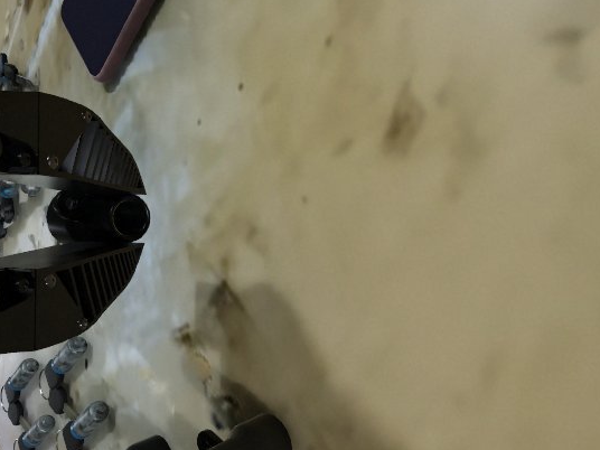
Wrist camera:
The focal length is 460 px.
The lateral shift required before the jaws line up with the black stepped cylinder seen at (246,444) is 2.0 inches right.
The lateral shift required before the jaws line up with the phone seen at (99,24) is 2.8 inches left.
For the fingertips to be even with the phone seen at (99,24), the arm must advance 4.1 inches.
